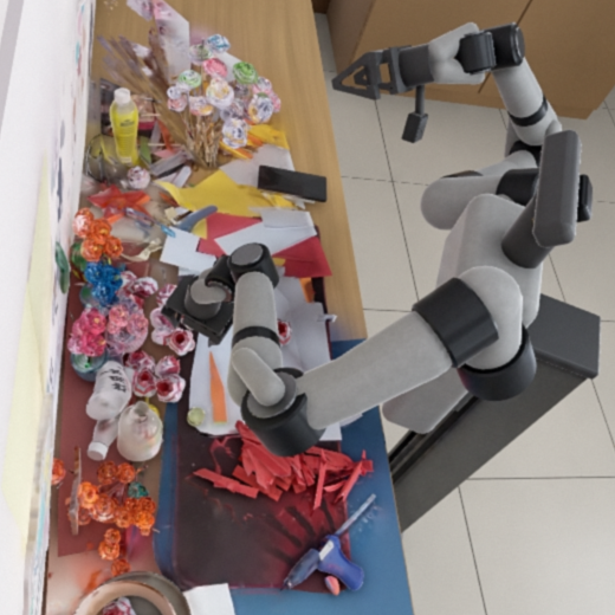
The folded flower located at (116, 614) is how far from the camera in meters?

Approx. 1.10 m.

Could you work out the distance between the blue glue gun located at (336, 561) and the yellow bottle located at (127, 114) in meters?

Approx. 0.96 m.

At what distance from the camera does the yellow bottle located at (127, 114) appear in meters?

Approx. 1.54 m.

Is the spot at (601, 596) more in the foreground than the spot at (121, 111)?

No.

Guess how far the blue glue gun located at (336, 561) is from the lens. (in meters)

Approx. 1.24 m.

